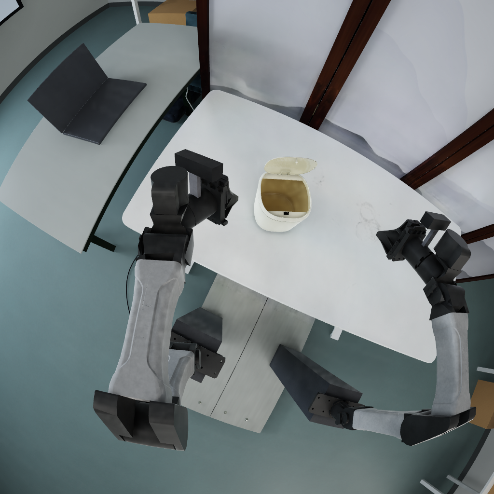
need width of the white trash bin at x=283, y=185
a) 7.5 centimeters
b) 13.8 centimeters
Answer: b
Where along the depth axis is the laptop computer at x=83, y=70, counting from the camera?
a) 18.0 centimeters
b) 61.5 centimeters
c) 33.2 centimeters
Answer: b
